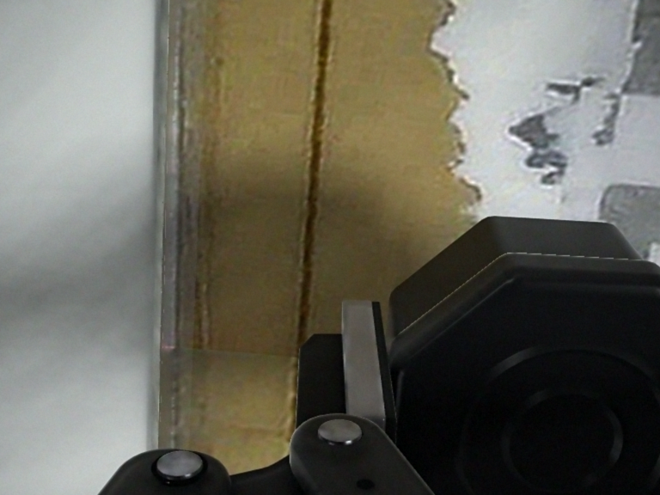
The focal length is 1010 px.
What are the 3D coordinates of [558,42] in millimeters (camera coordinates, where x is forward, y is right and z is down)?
(194, 43, -39)

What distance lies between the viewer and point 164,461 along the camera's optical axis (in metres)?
0.113

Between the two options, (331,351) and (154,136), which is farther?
(154,136)

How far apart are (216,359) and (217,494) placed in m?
0.108

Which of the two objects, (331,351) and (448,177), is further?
(448,177)

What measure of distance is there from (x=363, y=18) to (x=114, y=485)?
0.362 feet

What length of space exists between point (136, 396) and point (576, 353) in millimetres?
117

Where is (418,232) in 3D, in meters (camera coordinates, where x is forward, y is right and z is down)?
(0.208, 0.018, -0.003)

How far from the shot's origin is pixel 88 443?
23.0 cm

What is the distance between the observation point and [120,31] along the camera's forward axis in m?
0.195

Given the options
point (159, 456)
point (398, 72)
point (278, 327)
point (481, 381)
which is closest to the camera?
point (159, 456)

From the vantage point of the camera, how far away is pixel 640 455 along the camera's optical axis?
14.6cm

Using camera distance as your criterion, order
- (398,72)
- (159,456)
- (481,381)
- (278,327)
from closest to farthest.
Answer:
(159,456) < (481,381) < (398,72) < (278,327)

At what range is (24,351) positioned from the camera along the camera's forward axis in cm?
22.1

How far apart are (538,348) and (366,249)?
7.4 centimetres

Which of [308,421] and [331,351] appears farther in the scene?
[331,351]

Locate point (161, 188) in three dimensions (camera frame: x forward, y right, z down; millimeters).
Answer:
(205, -34, -12)

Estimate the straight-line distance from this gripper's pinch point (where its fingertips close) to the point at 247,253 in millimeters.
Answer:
66

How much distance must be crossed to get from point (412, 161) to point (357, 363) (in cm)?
7.0

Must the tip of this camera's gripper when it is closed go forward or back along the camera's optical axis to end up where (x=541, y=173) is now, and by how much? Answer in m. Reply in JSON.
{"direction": "forward", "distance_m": 0.034}

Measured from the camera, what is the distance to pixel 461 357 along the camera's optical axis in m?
0.140

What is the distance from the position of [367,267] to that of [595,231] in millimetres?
64

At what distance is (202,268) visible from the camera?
21.0 cm

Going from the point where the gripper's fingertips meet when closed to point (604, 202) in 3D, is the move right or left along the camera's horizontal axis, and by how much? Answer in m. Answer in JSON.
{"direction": "right", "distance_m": 0.023}

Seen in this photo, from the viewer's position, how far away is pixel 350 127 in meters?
0.199

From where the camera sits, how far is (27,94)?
0.199 m

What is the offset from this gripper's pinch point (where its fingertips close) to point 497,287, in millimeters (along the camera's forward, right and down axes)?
(-33, -11, -12)
